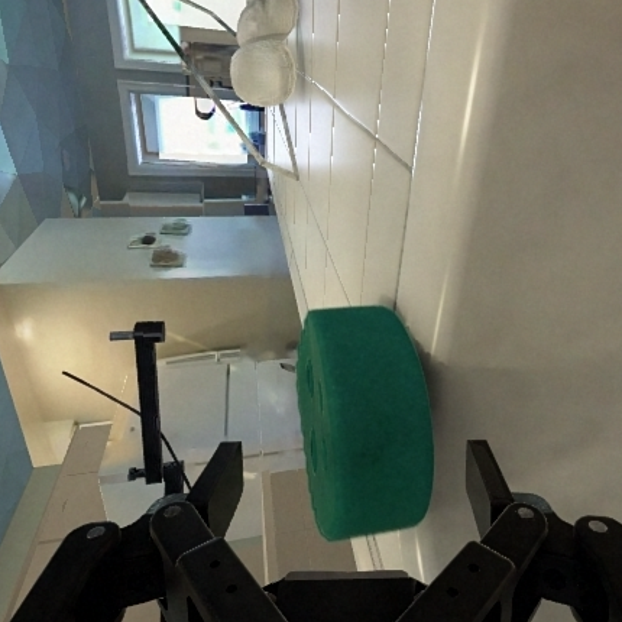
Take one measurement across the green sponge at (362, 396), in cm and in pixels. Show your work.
True size ~ 9.0 cm
Opposite edges: (351, 305), (379, 536)
Size in pixels = sqrt((379 - 351)**2 + (536 - 305)**2) = 233 px
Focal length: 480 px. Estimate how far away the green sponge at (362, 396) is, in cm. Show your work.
Depth = focal length * true size / size in pixels = 480 * 9.0 / 233 = 18.5 cm
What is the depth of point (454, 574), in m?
0.111
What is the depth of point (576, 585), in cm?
12.8
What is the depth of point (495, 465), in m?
0.163
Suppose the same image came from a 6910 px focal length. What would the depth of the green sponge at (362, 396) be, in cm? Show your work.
Depth = focal length * true size / size in pixels = 6910 * 9.0 / 233 = 266.9 cm
